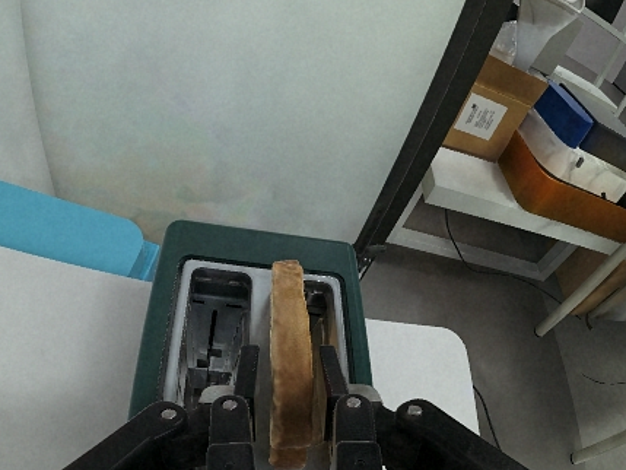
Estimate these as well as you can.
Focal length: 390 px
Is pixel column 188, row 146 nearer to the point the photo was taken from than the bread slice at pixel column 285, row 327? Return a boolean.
False
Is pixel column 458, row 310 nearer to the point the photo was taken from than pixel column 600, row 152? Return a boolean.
False
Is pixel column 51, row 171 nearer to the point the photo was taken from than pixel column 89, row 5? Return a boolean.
False
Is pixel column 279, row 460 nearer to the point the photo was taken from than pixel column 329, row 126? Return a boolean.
True
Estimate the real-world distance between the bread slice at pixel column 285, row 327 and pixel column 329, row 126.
My estimate is 584 mm.
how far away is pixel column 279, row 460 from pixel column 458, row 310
Roughly 1132 mm.
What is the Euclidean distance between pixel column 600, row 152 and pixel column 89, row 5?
About 1069 mm, straight-line.
